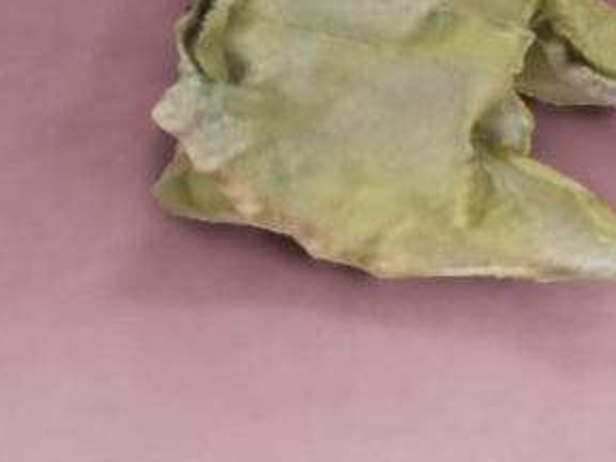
Looking at this photo, what's the depth of the crumpled green wrapper at (390,80)? No need to be exact. Somewhere near 34 centimeters.
Let me know the depth of the point at (319,65). No need to be exact. The depth is 34 centimeters.
Looking at this photo, what's the depth of the point at (570,137)? No need to be exact. It's about 37 centimeters away.
How far do you reckon the point at (499,129) is from the crumpled green wrapper at (390,80)? No need to be exact. Around 3 centimeters.
